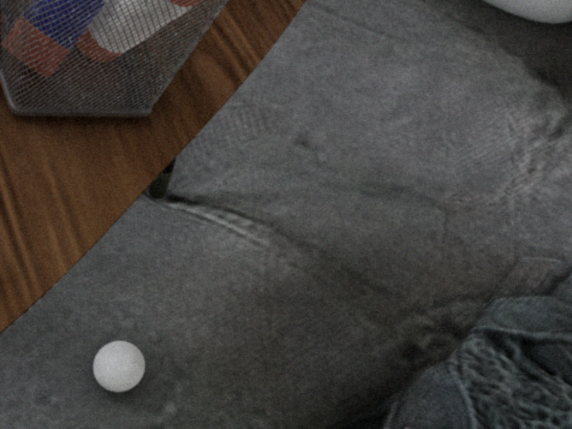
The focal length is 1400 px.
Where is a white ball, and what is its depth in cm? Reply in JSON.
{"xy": [113, 366], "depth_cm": 108.5}
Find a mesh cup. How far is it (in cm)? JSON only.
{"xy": [39, 94], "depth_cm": 64.7}
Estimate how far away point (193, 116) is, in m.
0.691
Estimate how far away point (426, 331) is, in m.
1.290
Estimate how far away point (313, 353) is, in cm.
122.0
